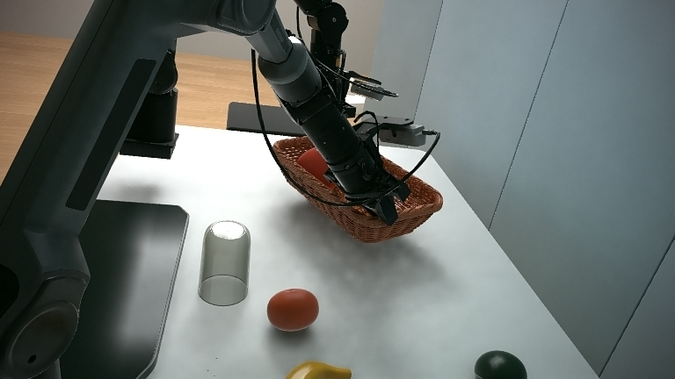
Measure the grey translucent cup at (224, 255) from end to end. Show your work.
Actual size ≈ 11.2 cm
Opposite edges: (222, 306), (227, 220)
Size in pixels = sqrt((227 - 222)^2 + (306 - 220)^2) = 86 px
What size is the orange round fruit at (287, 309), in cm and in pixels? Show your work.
Actual size ≈ 6.4 cm
Opposite edges: (267, 309), (319, 309)
Size in pixels = 319 - 267 = 52 px
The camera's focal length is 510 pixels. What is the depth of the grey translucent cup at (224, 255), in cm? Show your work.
Distance from the camera = focal length * actual size / size in pixels = 510 * 11.2 / 86 = 66.4 cm
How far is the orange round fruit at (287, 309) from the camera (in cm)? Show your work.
Distance from the camera = focal length * actual size / size in pixels = 510 * 6.4 / 52 = 62.8 cm
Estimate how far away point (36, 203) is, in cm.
31.5
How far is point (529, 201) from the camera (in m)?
1.050
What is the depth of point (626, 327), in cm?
82.0
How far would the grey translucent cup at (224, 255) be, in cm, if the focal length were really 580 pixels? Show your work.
Distance from the camera = focal length * actual size / size in pixels = 580 * 11.2 / 86 = 75.5 cm
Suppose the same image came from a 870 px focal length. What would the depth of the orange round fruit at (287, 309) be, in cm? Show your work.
Distance from the camera = focal length * actual size / size in pixels = 870 * 6.4 / 52 = 107.1 cm
